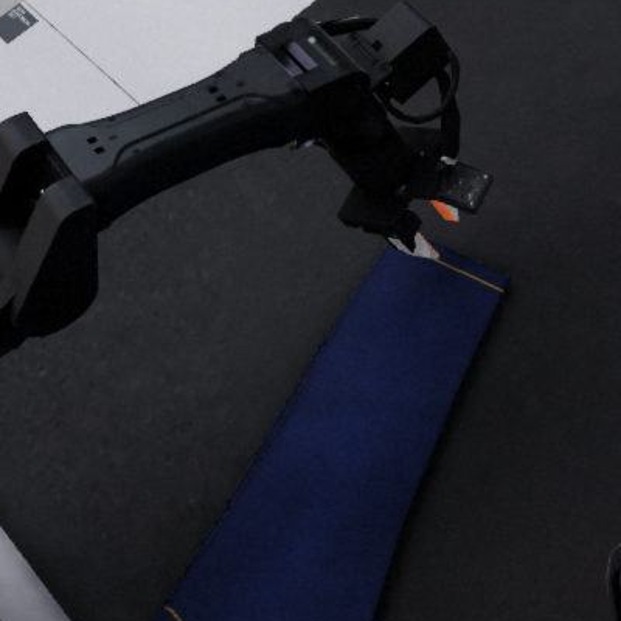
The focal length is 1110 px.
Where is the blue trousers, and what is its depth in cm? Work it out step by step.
Location: (320, 475)
Opposite edges: (267, 431), (406, 516)
Size in pixels = sqrt((406 - 267)^2 + (516 - 431)^2) = 163 px
Physical size ≈ 13.8 cm
Depth = focal length * physical size / size in pixels = 1110 * 13.8 / 163 = 94.0 cm
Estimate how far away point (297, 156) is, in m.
1.107
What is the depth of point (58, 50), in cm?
122.7
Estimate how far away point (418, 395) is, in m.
0.952
